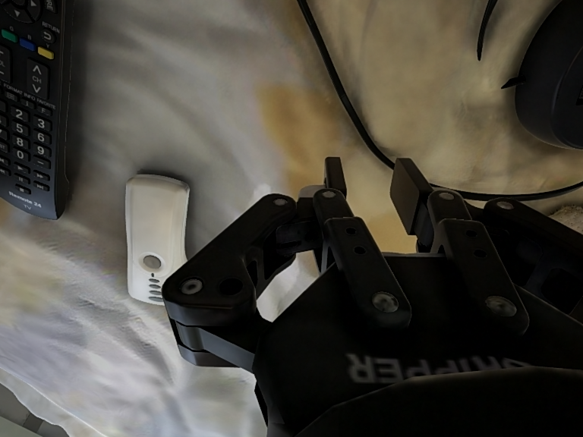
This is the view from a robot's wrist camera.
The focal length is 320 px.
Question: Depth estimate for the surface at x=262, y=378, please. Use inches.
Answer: 2.7 in

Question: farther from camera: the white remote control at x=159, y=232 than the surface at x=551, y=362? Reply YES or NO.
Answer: YES

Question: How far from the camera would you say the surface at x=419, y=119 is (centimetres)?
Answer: 22.4 cm

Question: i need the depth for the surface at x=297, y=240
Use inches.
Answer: 4.8 in

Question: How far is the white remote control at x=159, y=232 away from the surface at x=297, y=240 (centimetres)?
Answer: 17.6 cm

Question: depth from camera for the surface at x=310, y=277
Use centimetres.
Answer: 30.8 cm

